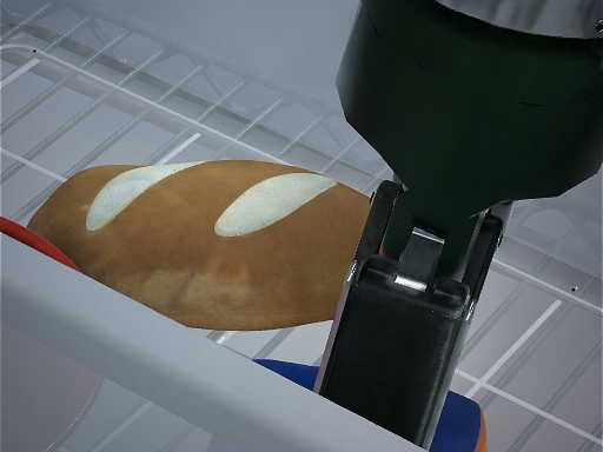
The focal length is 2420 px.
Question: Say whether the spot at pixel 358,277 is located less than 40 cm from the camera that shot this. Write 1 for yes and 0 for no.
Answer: 0

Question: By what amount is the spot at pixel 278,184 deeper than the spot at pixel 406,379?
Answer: 25.2 cm

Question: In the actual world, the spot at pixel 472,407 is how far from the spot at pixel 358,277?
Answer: 13.8 cm

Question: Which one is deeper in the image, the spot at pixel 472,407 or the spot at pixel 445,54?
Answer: the spot at pixel 472,407

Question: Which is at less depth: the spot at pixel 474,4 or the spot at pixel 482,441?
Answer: the spot at pixel 474,4

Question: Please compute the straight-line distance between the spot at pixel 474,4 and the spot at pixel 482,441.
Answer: 18.6 cm

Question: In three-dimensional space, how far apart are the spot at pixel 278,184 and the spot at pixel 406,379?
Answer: 26.0 cm

